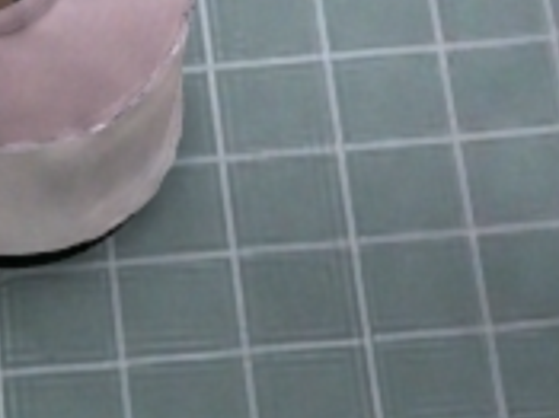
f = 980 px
For the spot at pixel (84, 71) and the spot at pixel (1, 228), whose distance to the camera is larger?
Answer:
the spot at pixel (1, 228)
What is the direct line distance between the spot at pixel (145, 183) and the spot at pixel (84, 71) (inches)? No need to be exact.
Answer:
3 inches
I want to know how far the spot at pixel (164, 97) is from the camera. I need it in inches. No need to be exact.
Answer:
12 inches
I need the actual distance from the spot at pixel (164, 97) to the spot at pixel (1, 228), not the on-screen one. I need it in inches. No need to be exact.
Answer:
3 inches
How far is the spot at pixel (52, 224) from me, looking through this camera (inches)? No need to be exact.
Answer:
13 inches
Check whether the distance from the camera to the spot at pixel (145, 183) exceeds 9 inches. Reply YES or NO.
Answer:
YES
